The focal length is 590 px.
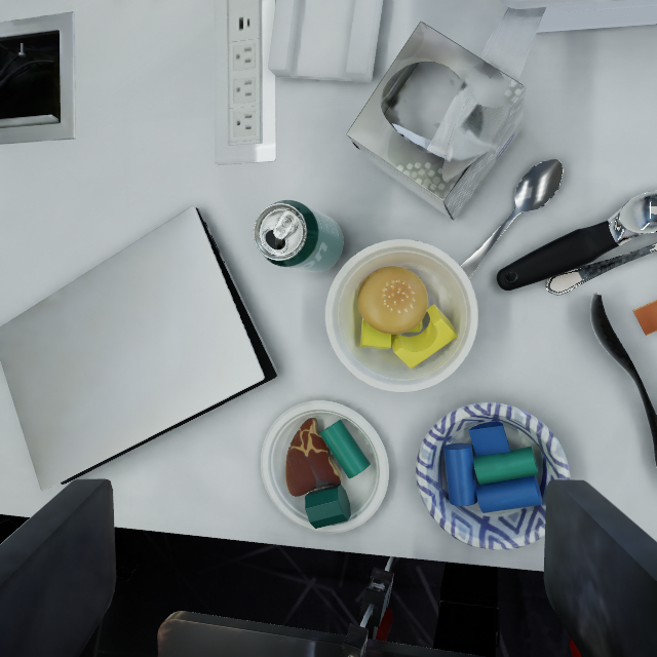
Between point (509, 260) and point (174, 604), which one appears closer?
point (509, 260)

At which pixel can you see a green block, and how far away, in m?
(350, 459), 0.641 m

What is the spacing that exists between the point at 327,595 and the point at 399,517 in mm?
958

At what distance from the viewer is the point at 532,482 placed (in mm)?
588

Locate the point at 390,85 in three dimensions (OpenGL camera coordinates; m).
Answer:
(0.057, 0.221, -0.534)

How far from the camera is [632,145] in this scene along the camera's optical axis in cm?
57.6

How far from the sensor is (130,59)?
72.6cm

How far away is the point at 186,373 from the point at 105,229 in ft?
0.743

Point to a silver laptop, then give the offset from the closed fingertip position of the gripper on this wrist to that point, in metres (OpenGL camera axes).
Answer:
(150, 358), offset (-0.212, -0.001, -0.587)

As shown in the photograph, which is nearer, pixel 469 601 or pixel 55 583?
pixel 55 583

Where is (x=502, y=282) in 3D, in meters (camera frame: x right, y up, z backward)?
(0.178, 0.047, -0.600)

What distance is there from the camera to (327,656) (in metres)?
0.535

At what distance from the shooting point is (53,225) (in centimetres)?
77.1

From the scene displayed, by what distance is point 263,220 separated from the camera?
56.2 centimetres

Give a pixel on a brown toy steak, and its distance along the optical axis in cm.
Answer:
[301, 456], 67.4 cm

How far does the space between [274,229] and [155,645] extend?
5.023 feet

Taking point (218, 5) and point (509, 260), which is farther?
point (218, 5)

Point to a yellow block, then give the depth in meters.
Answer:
(382, 339), 0.613 meters

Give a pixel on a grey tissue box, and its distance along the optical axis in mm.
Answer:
(412, 116), 556 mm

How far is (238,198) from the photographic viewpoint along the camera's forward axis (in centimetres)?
69.5

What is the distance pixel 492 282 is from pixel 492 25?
266mm

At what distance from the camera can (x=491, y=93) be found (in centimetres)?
48.8

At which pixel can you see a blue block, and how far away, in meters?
(493, 499), 0.598 meters
